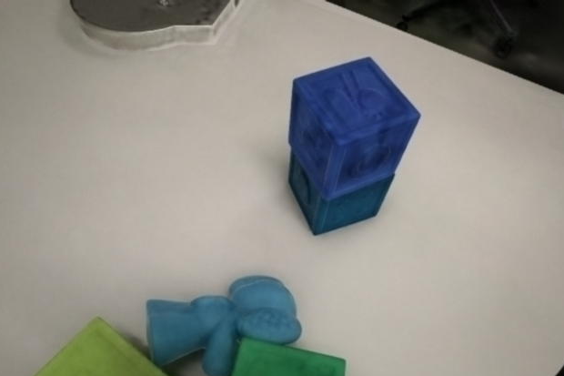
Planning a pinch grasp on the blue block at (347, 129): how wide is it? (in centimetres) 8.0
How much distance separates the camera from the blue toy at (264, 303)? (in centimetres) 21.8
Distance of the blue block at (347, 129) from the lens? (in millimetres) 199
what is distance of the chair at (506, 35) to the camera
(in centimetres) 154.2
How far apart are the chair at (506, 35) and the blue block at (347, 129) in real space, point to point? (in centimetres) 174.5
